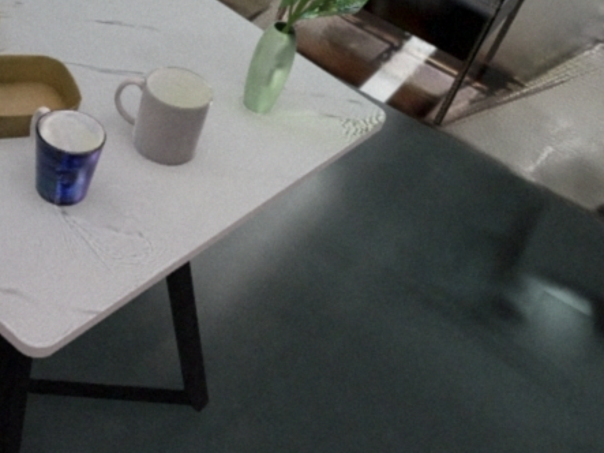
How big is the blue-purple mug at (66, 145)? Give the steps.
True span: about 10.9 cm
Edge pixels: (61, 205), (70, 109)
Apparent span = sqrt((70 - 61)^2 + (205 - 109)^2) = 96 px
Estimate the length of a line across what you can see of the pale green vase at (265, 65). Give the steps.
True span: about 5.4 cm
Edge pixels: (250, 60), (289, 73)
Apparent span = sqrt((289 - 250)^2 + (73 - 60)^2) = 41 px
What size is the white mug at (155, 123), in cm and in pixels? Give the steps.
True span: about 11.8 cm
Edge pixels: (145, 158), (172, 66)
Apparent span = sqrt((172 - 145)^2 + (158 - 66)^2) = 96 px
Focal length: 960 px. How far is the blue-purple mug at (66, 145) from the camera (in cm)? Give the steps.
Distance = focal length * true span / apparent span = 960 * 10.9 / 96 = 109.0 cm
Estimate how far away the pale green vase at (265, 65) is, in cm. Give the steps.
Distance = focal length * true span / apparent span = 960 * 5.4 / 41 = 126.4 cm
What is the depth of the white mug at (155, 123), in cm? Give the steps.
Distance = focal length * true span / apparent span = 960 * 11.8 / 96 = 118.0 cm
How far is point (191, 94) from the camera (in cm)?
120.7
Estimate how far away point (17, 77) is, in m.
1.229
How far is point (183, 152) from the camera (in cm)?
118.8
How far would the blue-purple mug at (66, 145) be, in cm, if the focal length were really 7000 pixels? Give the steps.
Distance = focal length * true span / apparent span = 7000 * 10.9 / 96 = 794.8 cm
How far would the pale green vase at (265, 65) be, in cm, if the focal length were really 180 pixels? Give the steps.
Distance = focal length * true span / apparent span = 180 * 5.4 / 41 = 23.7 cm
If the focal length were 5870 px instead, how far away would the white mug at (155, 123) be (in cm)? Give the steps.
Distance = focal length * true span / apparent span = 5870 * 11.8 / 96 = 721.5 cm
